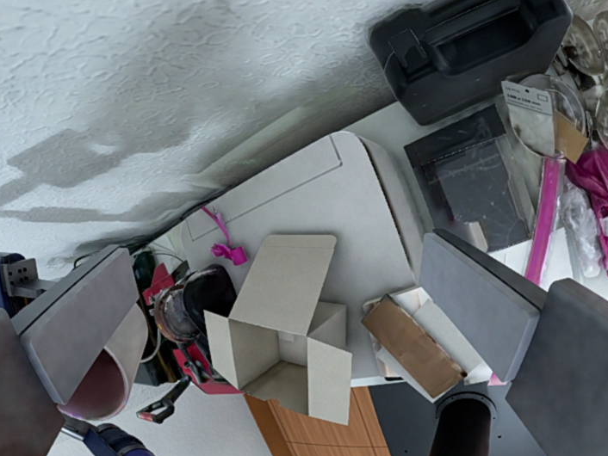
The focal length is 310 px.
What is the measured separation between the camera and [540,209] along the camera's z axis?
13.26 inches

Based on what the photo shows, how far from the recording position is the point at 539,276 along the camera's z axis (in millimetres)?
346

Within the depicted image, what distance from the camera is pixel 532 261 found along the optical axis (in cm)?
35.0

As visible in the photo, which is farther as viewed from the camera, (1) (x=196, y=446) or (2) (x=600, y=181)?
(1) (x=196, y=446)

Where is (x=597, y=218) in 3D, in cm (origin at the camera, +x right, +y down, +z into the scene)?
(42.8, -1.4, 30.7)

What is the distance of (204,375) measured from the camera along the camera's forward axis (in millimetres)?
642

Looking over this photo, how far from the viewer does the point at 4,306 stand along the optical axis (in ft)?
0.561

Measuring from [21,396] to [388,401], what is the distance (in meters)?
1.008

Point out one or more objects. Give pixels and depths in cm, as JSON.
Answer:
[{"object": "black tool case", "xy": [449, 68], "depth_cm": 26.7}, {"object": "open cardboard box", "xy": [260, 364], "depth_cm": 40.6}, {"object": "flat brown rectangle", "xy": [380, 318], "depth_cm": 33.5}, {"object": "dark grey flat slab", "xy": [467, 200], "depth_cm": 40.0}]

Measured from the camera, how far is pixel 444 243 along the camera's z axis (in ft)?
0.260

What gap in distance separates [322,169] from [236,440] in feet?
5.476

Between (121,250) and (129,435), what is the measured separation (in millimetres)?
480

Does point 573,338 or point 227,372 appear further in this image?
point 227,372

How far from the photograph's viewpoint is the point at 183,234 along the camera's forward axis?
0.531 m

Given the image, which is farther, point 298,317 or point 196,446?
point 196,446

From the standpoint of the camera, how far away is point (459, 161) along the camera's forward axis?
39.8 centimetres

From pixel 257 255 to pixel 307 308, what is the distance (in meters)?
0.115

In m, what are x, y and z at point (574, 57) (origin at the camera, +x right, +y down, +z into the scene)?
(0.382, -0.237, 0.266)
